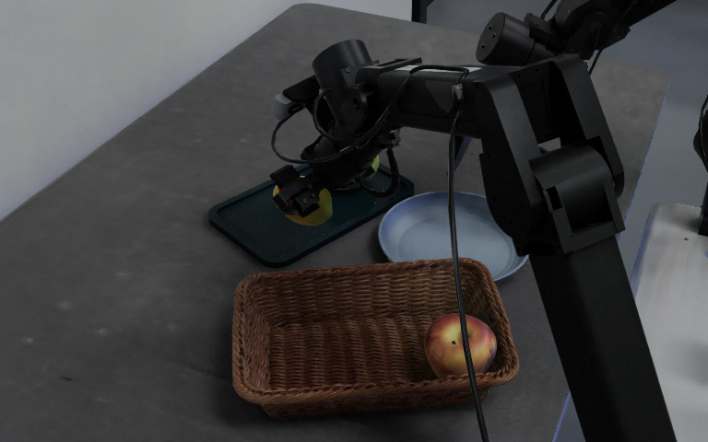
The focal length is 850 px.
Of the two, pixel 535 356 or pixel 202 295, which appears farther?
pixel 202 295

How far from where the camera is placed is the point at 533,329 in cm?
99.7

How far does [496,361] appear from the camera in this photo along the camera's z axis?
89.1 centimetres

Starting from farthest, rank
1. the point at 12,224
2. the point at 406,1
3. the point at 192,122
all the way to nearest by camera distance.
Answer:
the point at 406,1, the point at 192,122, the point at 12,224

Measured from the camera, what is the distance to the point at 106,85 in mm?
1303

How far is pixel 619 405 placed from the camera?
61.1 cm

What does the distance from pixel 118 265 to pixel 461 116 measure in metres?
0.600

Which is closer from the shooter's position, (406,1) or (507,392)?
(507,392)

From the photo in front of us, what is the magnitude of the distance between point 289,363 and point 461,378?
0.661ft

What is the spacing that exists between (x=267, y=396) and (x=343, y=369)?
12.2cm

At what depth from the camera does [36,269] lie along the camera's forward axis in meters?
1.084

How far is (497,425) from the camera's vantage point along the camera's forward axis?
88.2cm

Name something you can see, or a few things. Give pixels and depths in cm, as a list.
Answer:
- brown wicker basket (367, 330): 97.2 cm

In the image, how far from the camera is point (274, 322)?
98.3cm

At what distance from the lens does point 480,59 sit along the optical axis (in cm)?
98.8

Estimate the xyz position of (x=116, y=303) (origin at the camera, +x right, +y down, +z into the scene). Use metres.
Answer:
(-0.287, 0.100, 1.033)

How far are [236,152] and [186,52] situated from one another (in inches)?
10.60

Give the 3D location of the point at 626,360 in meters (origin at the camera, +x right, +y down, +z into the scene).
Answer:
(0.196, 0.101, 0.615)
